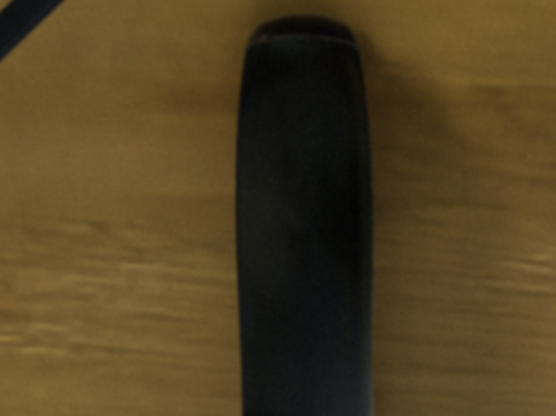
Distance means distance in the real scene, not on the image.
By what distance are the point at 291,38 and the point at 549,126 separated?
0.075m

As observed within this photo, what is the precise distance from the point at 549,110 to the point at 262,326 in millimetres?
96

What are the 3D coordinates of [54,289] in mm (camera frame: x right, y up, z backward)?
(-60, -22, -220)

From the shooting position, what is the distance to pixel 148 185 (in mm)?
210

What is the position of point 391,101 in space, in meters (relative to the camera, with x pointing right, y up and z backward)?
(0.029, 0.027, -0.200)

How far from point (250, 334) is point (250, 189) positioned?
0.029m

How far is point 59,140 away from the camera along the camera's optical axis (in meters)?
0.208

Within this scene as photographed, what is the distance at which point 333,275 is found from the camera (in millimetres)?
157

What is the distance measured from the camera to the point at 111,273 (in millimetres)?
218

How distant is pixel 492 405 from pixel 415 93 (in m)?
0.093

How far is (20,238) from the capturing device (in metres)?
0.216

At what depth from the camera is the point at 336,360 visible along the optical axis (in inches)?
6.31

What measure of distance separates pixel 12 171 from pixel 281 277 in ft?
0.296

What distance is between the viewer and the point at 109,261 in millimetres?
217

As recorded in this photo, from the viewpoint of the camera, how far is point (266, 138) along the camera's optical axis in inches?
6.37

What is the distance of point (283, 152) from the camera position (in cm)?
16.0

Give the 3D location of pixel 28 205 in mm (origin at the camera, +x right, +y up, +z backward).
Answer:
(-65, 1, -213)
